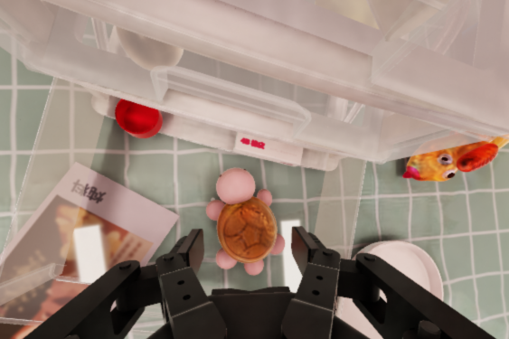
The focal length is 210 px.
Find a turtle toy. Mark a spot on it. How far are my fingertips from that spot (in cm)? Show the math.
Where the fingertips would meet: pixel (247, 241), depth ≈ 14.9 cm
Turtle toy: pixel (240, 235), depth ≈ 14.6 cm
Ahead = object depth - fingertip depth = 14.6 - 14.9 = -0.3 cm
Right of the fingertips ≈ -0.5 cm
Down from the fingertips ≈ -0.4 cm
Straight-line distance = √(ahead² + right² + down²) = √((-0.3)² + (-0.5)² + (-0.4)²) = 0.7 cm
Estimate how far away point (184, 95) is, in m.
0.115
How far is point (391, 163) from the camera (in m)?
0.215
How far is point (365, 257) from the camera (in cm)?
9.9
